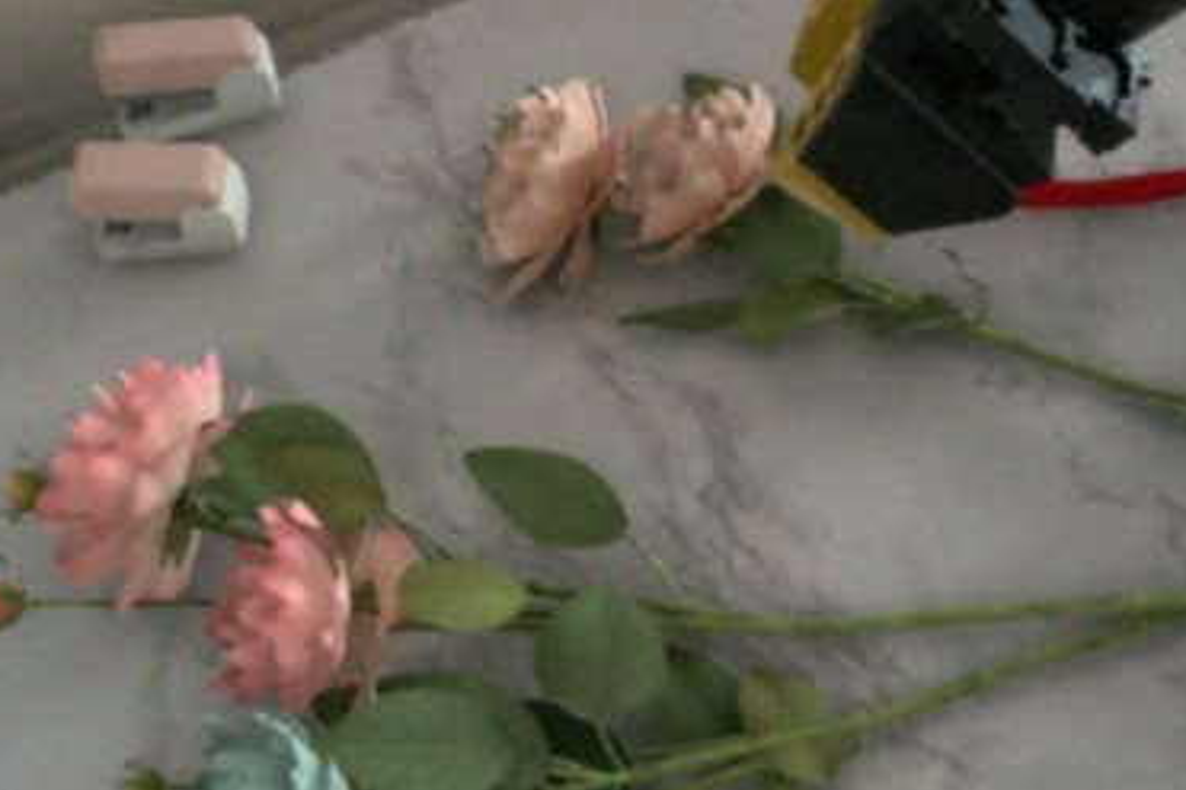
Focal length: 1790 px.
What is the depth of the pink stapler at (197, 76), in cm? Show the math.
Real size ≈ 6.7 cm
Edge pixels: (102, 87), (274, 68)
Size in pixels = √((274 − 102)² + (87 − 68)²) = 173 px
Depth = focal length × real size / size in pixels = 1790 × 6.7 / 173 = 69.3 cm
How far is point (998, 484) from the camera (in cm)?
56.8
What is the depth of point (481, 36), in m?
0.72
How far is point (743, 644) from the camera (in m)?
0.55
